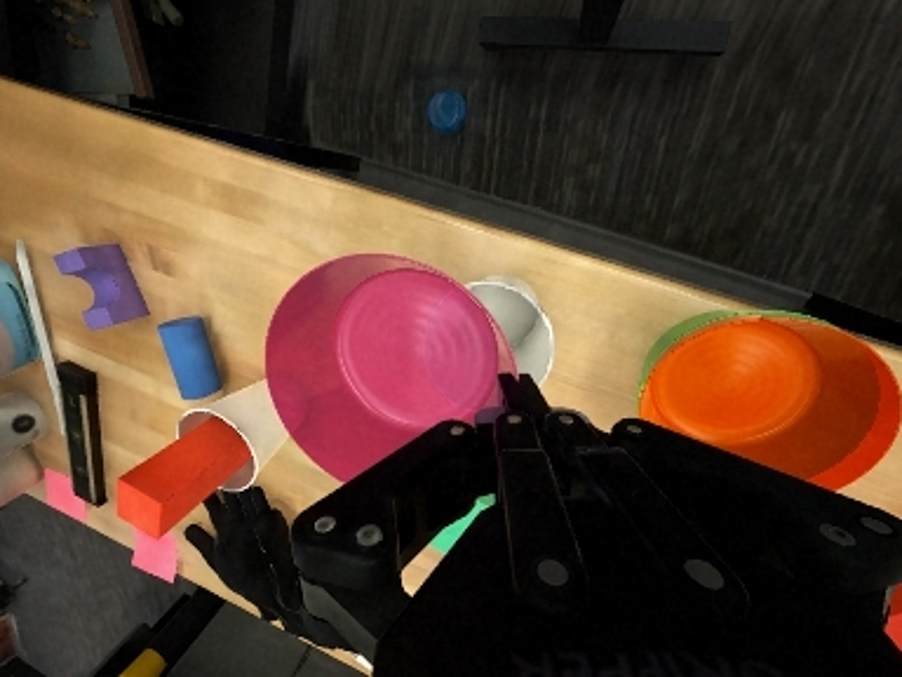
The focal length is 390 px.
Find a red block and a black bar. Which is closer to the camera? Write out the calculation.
Red block: at (186, 480), depth ≈ 26.7 cm
Black bar: at (83, 478), depth ≈ 52.8 cm
Depths: 26.7 < 52.8
Closer: red block
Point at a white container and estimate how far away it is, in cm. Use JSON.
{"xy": [17, 424], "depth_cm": 50.1}
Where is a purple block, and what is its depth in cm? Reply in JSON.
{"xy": [109, 269], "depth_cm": 37.9}
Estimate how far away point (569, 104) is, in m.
1.089
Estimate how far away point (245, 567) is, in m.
0.467
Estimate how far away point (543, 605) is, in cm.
6.0
